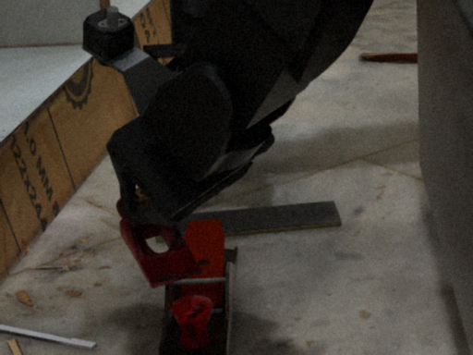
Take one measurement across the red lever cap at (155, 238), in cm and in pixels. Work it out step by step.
True span ≈ 3.8 cm
Opposite edges: (131, 252), (177, 226)
Span in the image = √((177 − 131)² + (252 − 226)²) = 53 px
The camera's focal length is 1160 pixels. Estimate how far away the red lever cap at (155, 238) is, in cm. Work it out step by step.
Depth = focal length × true span / span in the image = 1160 × 3.8 / 53 = 83.2 cm
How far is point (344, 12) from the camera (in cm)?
58.3
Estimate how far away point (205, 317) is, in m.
0.83
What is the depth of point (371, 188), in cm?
111.1
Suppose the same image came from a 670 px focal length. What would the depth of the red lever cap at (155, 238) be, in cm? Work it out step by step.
Depth = focal length × true span / span in the image = 670 × 3.8 / 53 = 48.0 cm
